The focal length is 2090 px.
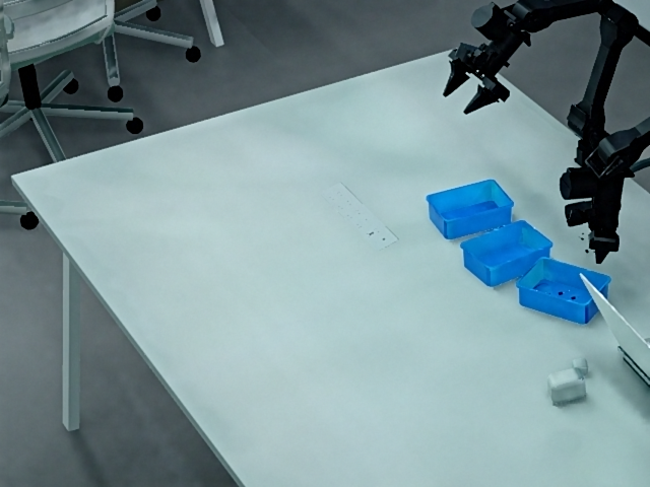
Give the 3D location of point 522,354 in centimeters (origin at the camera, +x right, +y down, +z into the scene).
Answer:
(40.4, 22.7, 426.3)

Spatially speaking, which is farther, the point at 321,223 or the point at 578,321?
the point at 321,223

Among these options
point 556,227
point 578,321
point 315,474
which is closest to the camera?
point 315,474

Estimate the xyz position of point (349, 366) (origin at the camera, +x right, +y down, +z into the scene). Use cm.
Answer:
(5.1, 25.2, 426.6)

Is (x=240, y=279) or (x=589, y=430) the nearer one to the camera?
(x=589, y=430)

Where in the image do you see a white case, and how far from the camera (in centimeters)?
(573, 377), 410.0 centimeters

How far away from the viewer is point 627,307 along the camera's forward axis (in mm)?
4375

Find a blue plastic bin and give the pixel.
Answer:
(489, 198)

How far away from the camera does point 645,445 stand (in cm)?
399.5

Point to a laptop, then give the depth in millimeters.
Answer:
(638, 356), 4067 millimeters

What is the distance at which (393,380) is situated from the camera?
4.217 metres

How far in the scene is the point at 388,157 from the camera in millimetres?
4943

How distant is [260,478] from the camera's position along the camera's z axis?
3.988 m

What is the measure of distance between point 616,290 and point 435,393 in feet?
1.687

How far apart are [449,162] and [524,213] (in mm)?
285

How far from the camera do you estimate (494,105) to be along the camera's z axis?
5.119 metres

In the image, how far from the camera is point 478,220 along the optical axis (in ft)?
15.184

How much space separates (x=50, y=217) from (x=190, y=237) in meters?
0.352

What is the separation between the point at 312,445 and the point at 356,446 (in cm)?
8.8

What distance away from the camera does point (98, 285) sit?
14.998 feet
